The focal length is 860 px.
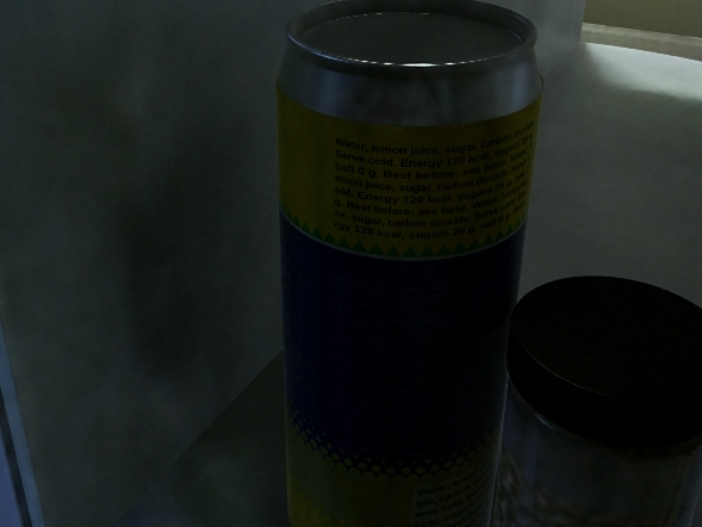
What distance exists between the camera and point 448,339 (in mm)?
187

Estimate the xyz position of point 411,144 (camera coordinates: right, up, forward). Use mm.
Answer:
(11, 22, 161)

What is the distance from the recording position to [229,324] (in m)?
0.28

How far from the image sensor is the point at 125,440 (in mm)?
245

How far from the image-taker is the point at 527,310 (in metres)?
0.19

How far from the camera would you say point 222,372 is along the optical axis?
0.28 metres

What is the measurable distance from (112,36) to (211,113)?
0.05 m

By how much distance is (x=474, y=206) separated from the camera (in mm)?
171

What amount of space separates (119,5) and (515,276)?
11.1 cm

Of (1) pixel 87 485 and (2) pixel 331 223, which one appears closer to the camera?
(2) pixel 331 223

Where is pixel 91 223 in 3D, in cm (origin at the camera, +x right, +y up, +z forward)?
(-6.4, 1.0, 20.7)

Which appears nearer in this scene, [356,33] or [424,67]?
[424,67]

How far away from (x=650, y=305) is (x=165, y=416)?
5.70 inches

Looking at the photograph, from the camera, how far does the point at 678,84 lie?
22.30 inches

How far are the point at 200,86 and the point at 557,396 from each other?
0.13 m

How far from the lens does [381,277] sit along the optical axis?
6.98 inches
